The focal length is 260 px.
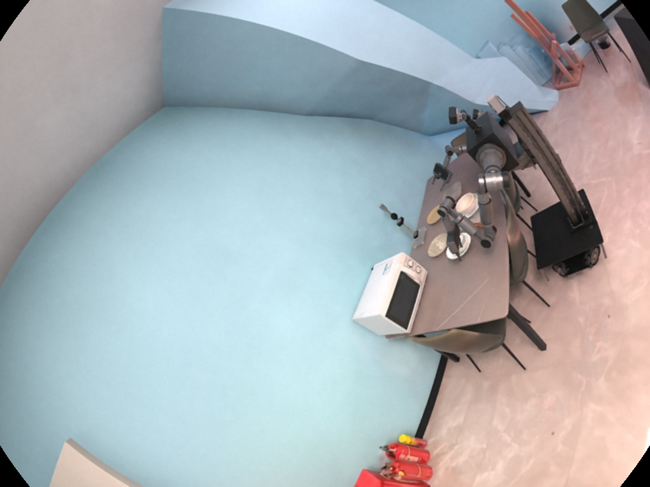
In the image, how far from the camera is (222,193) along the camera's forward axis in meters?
1.591

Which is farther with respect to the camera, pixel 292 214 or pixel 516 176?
pixel 516 176

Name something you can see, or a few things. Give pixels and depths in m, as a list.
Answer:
- clear stand (419, 236): 2.019 m
- extinguisher (397, 464): 1.172 m
- white microwave (402, 275): 1.564 m
- chair (517, 240): 1.193 m

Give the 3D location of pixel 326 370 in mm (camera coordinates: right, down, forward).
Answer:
(10, 776, 1490)

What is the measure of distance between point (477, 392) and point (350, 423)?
937 millimetres

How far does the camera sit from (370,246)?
1.973 metres

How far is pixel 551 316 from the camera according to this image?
1277mm

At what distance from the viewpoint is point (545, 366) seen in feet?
3.668

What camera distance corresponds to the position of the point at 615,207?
1.064 meters

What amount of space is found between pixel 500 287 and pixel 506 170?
0.589 m

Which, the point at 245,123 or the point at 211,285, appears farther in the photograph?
the point at 245,123

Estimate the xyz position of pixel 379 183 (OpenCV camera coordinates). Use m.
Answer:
(0.483, -0.534, 2.273)

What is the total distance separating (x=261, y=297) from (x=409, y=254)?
1284 mm

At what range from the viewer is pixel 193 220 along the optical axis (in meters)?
1.450

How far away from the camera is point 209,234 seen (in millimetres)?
1468

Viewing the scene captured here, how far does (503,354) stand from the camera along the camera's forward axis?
147.4 cm

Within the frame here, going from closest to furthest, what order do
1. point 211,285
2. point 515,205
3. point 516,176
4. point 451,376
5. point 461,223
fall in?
point 461,223 → point 211,285 → point 515,205 → point 451,376 → point 516,176

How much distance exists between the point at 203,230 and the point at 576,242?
229.3 centimetres
